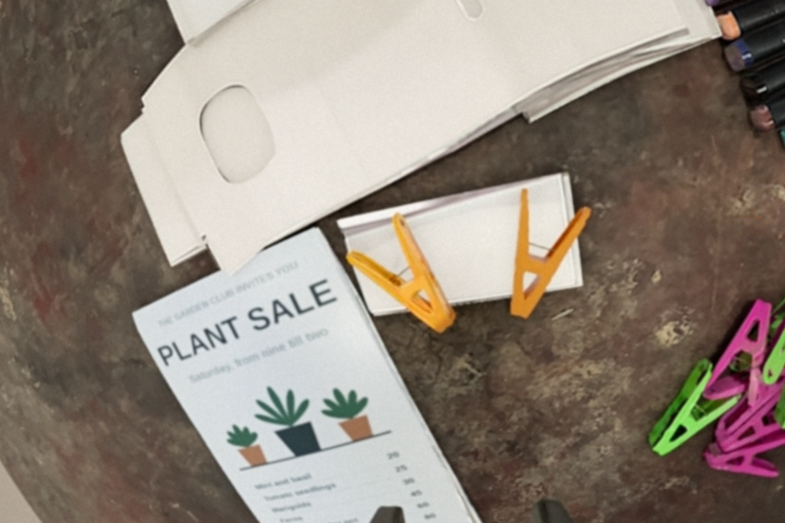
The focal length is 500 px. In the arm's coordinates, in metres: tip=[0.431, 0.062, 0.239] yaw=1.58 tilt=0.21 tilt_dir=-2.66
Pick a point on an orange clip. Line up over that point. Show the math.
Orange clip: at (522, 264)
Spot straight below the gripper: (490, 299)
Error right in the image ≈ 0.013 m
Error up in the image ≈ 0.021 m
Image right, in the arm's axes = (cos(yaw), sin(yaw)) = (cos(1.58), sin(1.58)) = (-0.009, 1.000)
Image up, in the arm's axes = (-sin(yaw), cos(yaw)) = (-1.000, -0.009)
Move = error right × image right + error up × image up = 0.013 × (-0.009, 1.000) + 0.021 × (-1.000, -0.009) = (-0.021, 0.013) m
Target = tip + move = (0.431, 0.062) + (-0.021, 0.013) = (0.410, 0.075) m
Length of the move = √((-0.021)² + 0.013²) = 0.025 m
Lined up before moving (within 0.02 m)? 0.025 ≥ 0.02, so no
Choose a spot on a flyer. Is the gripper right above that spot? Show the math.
Flyer: at (328, 436)
Spot straight below the gripper: (490, 299)
Error right in the image ≈ -0.090 m
Error up in the image ≈ -0.085 m
Image right, in the arm's axes = (cos(yaw), sin(yaw)) = (cos(1.58), sin(1.58)) = (-0.009, 1.000)
Image up, in the arm's axes = (-sin(yaw), cos(yaw)) = (-1.000, -0.009)
Move = error right × image right + error up × image up = -0.090 × (-0.009, 1.000) + (-0.085) × (-1.000, -0.009) = (0.086, -0.089) m
Target = tip + move = (0.431, 0.062) + (0.086, -0.089) = (0.517, -0.027) m
Length of the move = √(0.086² + (-0.089)²) = 0.124 m
Lined up (within 0.02 m)? 0.124 ≥ 0.02, so no
